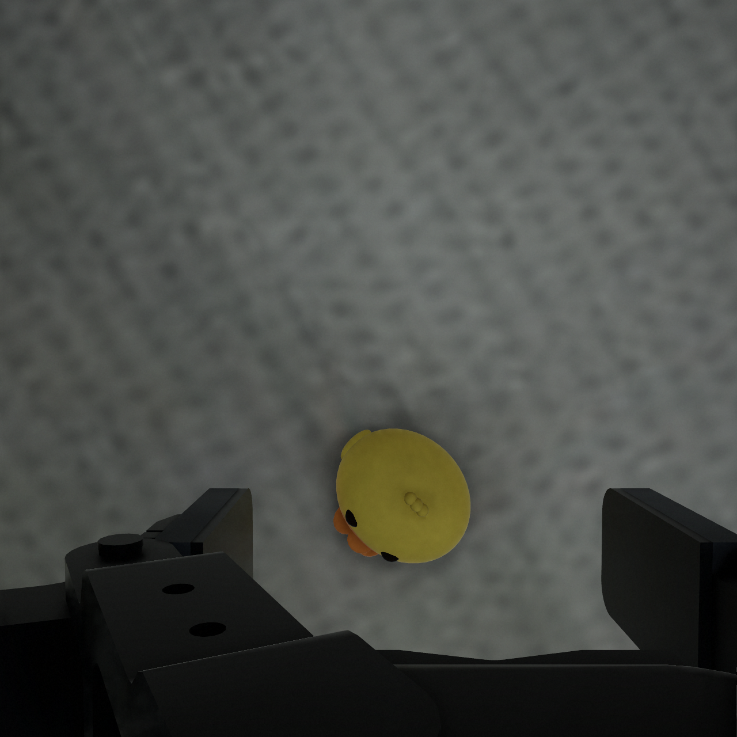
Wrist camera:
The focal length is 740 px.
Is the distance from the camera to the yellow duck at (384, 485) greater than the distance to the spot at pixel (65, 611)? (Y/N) Y
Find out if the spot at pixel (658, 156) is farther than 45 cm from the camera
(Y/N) N
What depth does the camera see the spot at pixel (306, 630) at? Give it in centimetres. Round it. 5
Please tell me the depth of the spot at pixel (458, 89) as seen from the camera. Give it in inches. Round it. 8
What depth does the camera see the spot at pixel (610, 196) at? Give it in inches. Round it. 8
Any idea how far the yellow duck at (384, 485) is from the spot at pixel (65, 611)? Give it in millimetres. 89
